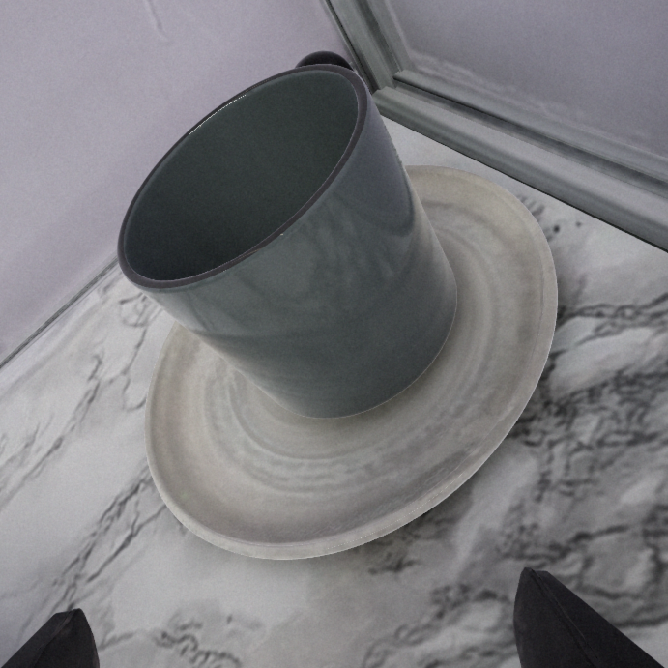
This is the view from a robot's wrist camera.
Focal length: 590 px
Input: How far away from the fingertips is the gray mug located at (340, 219)? Reply in plain English.
Output: The gray mug located at (340, 219) lies roughly 104 millimetres from the fingertips.
Input: Gripper pointing at the spot at (157, 461) with under 40 millimetres of offset from its axis? Answer yes or no.
Output: No.
Input: What's the approach distance from the fingertips to the spot at (157, 461)? Reply in plain English.
Output: The forward offset of the spot at (157, 461) from the gripper's fingertips along the gripper's pointing direction is 143 millimetres.
Input: To get the spot at (459, 156) straight ahead of the gripper, up or down in its camera view? Reply in plain English.
Output: To point right at the spot at (459, 156), the image-frame shift for the gripper is up.
Input: In this image, is the spot at (566, 357) less than 210 millimetres from the tips of the fingers? Answer yes or no.
Output: Yes.
